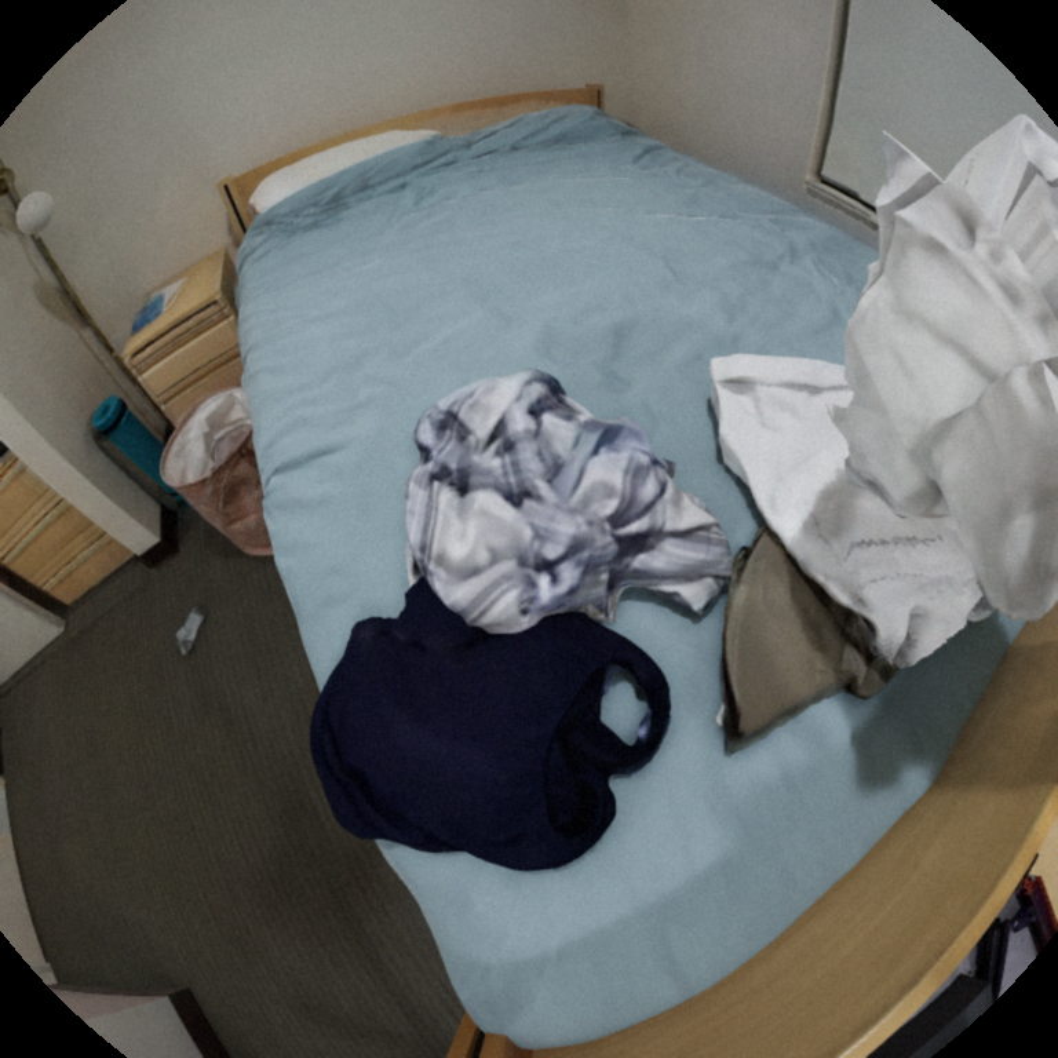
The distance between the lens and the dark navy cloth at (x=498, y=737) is 0.27 m.
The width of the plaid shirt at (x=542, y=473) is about 0.22 m.
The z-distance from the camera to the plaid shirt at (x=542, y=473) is 0.34 m.
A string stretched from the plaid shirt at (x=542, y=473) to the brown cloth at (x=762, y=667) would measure 0.23 m.
